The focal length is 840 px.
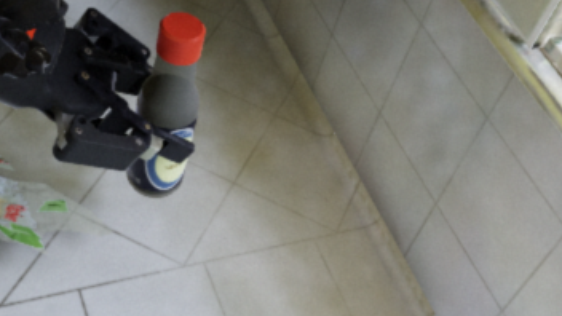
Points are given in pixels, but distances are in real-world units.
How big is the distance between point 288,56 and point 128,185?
0.841 feet

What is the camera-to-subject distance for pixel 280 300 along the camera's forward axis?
730 millimetres

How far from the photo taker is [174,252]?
737 millimetres

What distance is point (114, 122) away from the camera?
1.984ft

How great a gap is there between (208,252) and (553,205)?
0.306m

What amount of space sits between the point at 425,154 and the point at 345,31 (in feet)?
0.533

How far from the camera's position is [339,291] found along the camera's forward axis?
2.466ft

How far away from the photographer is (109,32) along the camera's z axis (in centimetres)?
64.7

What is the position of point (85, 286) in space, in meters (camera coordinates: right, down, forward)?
(-0.161, 0.106, 0.695)

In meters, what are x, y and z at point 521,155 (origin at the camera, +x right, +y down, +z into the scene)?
(0.176, -0.002, 0.609)

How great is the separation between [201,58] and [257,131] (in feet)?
0.374

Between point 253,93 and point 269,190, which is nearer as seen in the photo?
point 269,190

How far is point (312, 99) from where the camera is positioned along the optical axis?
0.892 m

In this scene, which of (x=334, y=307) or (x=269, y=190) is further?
(x=269, y=190)

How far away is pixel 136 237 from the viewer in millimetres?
738

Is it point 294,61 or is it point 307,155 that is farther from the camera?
point 294,61

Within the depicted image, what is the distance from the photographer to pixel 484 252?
66.6 centimetres
